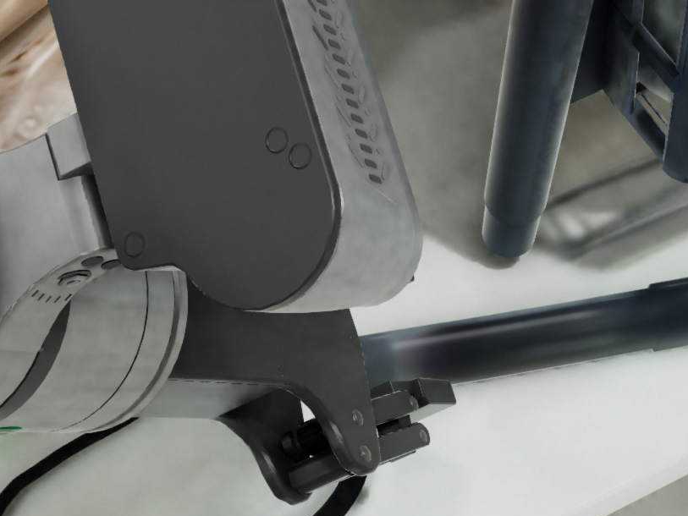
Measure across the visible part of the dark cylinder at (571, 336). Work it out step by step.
True size ≈ 2.0 cm
Endpoints: (565, 302), (576, 363)
Size in the image = √((576 − 565)² + (363 − 302)²) = 62 px
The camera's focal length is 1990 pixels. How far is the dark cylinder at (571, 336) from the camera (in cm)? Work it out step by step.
Depth = focal length × true size / size in the image = 1990 × 2.0 / 62 = 64.2 cm
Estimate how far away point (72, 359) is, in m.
0.41
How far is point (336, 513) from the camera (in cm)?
58.9
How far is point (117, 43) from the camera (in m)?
0.37
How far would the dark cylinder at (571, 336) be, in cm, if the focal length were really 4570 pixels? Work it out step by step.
Depth = focal length × true size / size in the image = 4570 × 2.0 / 62 = 147.4 cm
